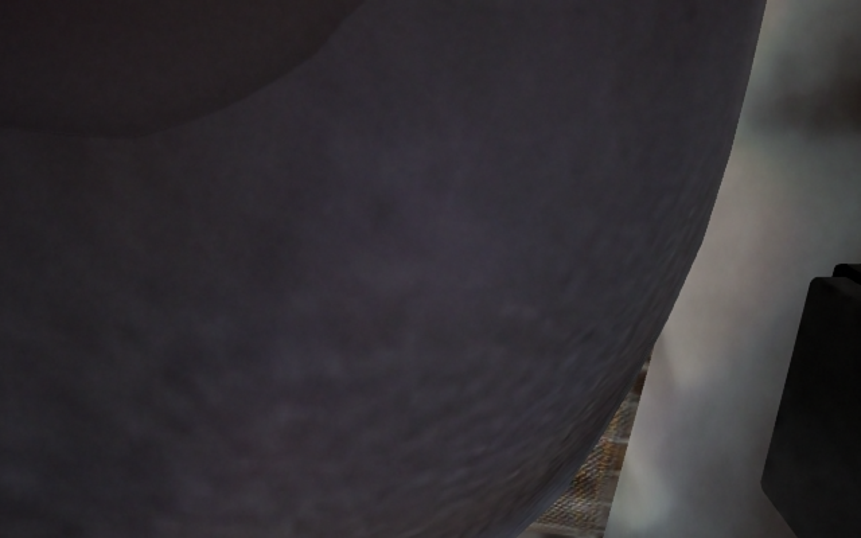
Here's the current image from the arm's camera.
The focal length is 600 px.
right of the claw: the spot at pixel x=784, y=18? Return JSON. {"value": true}
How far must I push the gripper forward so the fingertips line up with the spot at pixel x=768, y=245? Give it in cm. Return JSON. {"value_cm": 27.7}
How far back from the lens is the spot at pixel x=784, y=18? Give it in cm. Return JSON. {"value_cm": 35.5}
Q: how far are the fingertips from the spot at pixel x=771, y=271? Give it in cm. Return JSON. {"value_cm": 34.3}
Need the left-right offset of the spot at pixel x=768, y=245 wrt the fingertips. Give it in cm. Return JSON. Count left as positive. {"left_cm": -19.9}
